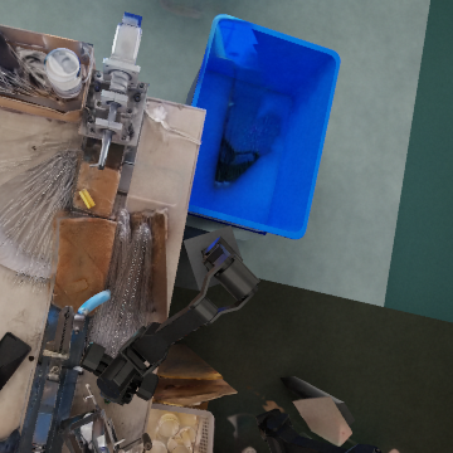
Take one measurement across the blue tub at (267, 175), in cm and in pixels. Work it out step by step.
True size ≈ 64.5 cm
Opposite edges: (236, 226), (276, 31)
Size in pixels = √((276 − 236)² + (226 − 31)²) = 199 px
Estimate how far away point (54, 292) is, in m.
1.11
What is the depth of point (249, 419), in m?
1.88
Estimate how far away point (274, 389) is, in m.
1.91
